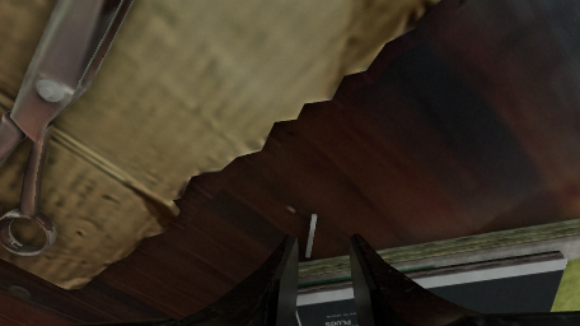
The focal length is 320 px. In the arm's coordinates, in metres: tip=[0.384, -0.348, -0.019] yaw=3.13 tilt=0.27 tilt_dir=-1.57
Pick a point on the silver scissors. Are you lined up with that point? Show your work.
Silver scissors: pixel (84, 31)
Spot straight below the gripper: (321, 212)
Gap right in the picture ≈ -0.074 m
Gap up in the picture ≈ 0.084 m
Picture right, in the arm's axes = (cos(yaw), sin(yaw)) = (cos(3.13), sin(3.13)) = (-1.000, 0.012)
Picture up, in the arm's axes = (-sin(yaw), cos(yaw)) = (-0.012, -1.000)
Move = gap right × picture right + gap up × picture up = -0.074 × (-1.000, 0.012) + 0.084 × (-0.012, -1.000) = (0.073, -0.085) m
New position = tip + move = (0.384, -0.348) + (0.073, -0.085) = (0.457, -0.433) m
Distance to move = √(0.073² + (-0.085)²) = 0.112 m
Lined up (within 0.02 m)? 0.112 ≥ 0.02, so no
